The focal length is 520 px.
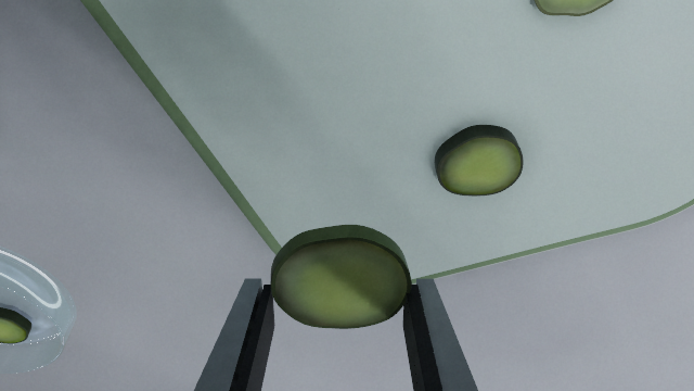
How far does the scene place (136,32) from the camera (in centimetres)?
16.3

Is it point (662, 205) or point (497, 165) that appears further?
point (662, 205)

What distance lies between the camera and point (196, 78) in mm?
175

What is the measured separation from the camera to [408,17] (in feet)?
0.528

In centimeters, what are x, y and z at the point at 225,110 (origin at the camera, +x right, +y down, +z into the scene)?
(-4.3, -3.0, 18.4)

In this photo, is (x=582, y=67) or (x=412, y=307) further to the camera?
(x=582, y=67)

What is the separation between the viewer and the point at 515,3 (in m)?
0.158

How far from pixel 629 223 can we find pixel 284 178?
5.94 inches

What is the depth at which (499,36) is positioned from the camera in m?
0.165

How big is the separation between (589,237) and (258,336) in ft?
0.586

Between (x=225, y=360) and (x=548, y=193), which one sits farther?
(x=548, y=193)

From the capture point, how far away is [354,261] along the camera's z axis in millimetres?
115

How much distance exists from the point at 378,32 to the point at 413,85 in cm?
2.3

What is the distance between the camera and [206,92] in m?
0.179

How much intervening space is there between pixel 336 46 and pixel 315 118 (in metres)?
0.030

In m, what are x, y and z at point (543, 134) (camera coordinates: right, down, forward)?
(0.073, -0.023, 0.192)

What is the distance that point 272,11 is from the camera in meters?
0.159
